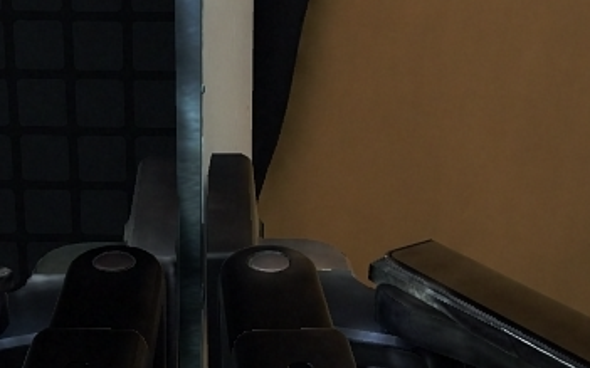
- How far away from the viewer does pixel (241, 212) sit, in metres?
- I'd estimate 0.172 m.
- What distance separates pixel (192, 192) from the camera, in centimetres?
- The camera is 17.8 cm from pixel (192, 192).
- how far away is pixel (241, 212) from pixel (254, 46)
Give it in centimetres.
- It comes to 21.6 cm.
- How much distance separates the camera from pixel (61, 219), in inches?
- Looks like 15.7 in.
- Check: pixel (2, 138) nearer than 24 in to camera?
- Yes
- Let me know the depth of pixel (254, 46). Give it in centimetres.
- Looks like 38.4 cm.
